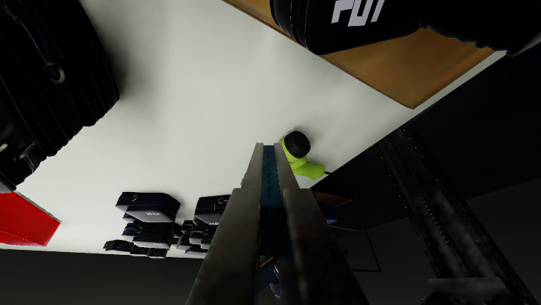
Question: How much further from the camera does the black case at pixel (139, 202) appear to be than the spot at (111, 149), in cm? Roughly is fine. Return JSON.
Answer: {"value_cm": 17}

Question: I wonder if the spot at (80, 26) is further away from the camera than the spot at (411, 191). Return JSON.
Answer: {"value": false}

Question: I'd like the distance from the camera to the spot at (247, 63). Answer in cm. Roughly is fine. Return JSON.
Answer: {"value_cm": 26}

